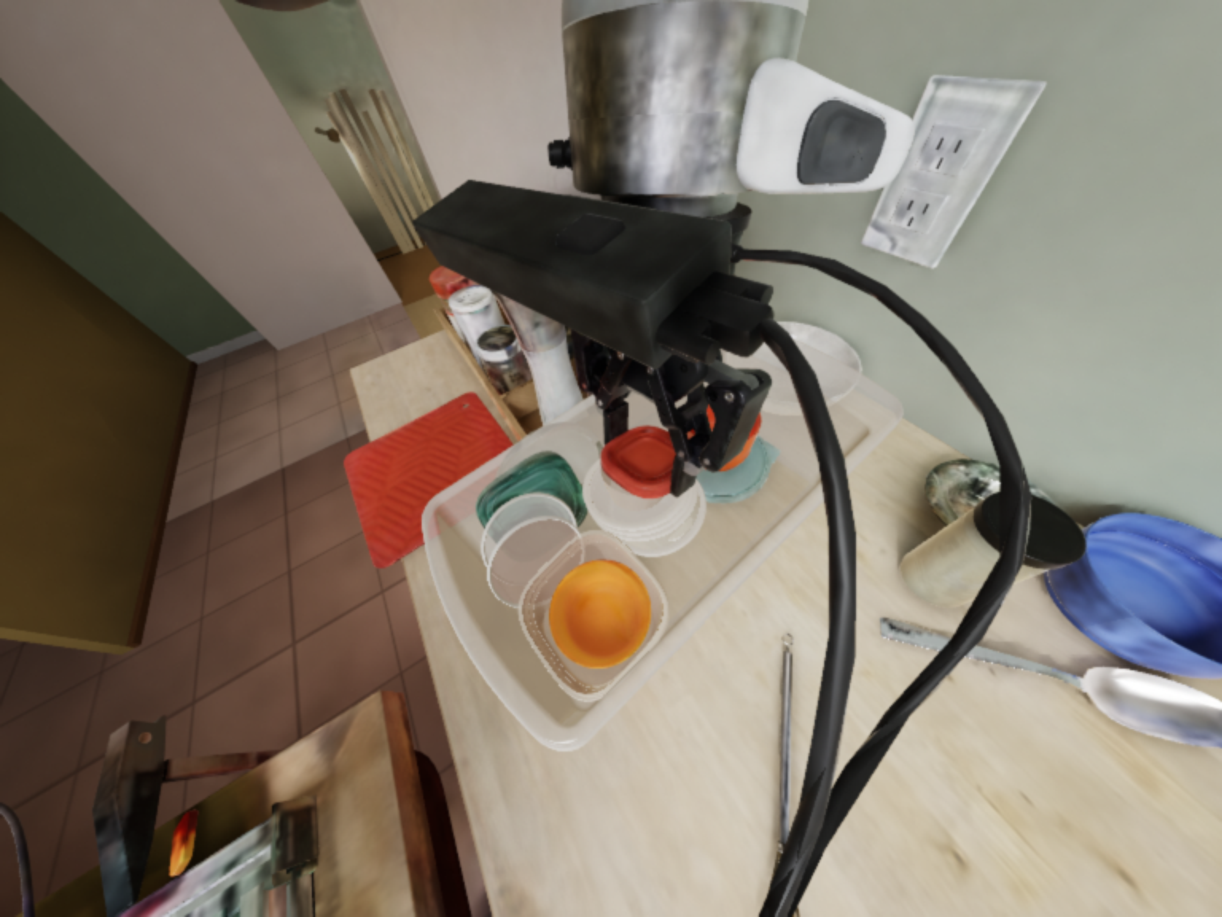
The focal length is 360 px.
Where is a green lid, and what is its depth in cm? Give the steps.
Location: (540, 465)
Edge pixels: (483, 490), (582, 488)
Size in the image = √((582 − 483)² + (490 − 488)²) = 99 px
Real size ≈ 8.5 cm
Distance = focal length × real size / size in the image = 360 × 8.5 / 99 = 30.9 cm
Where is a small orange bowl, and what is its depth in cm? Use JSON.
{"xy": [591, 608], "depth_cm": 30.6}
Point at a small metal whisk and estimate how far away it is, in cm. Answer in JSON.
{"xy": [783, 807], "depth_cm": 22.4}
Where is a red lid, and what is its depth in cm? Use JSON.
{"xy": [649, 444], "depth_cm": 29.4}
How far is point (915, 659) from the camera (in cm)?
27.1
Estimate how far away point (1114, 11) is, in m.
0.195
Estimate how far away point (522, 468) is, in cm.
28.8
